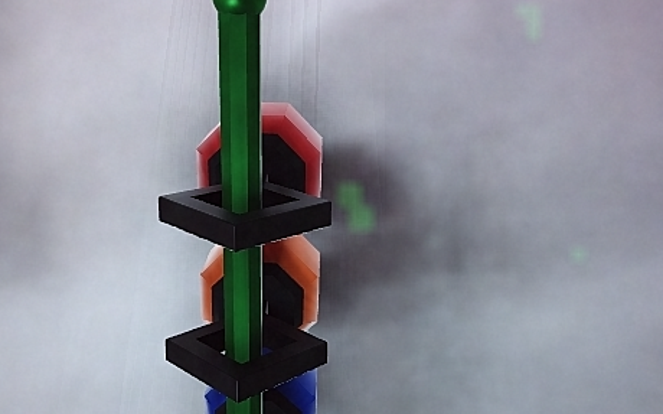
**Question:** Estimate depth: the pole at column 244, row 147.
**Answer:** Somewhere near 8.0 cm.

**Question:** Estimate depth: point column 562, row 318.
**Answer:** Somewhere near 13.5 cm.

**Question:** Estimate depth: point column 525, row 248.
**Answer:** Somewhere near 13.2 cm.

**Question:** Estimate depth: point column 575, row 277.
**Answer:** Somewhere near 13.3 cm.

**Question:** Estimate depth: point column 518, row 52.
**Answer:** Somewhere near 12.3 cm.

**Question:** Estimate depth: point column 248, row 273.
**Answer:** Somewhere near 8.4 cm.

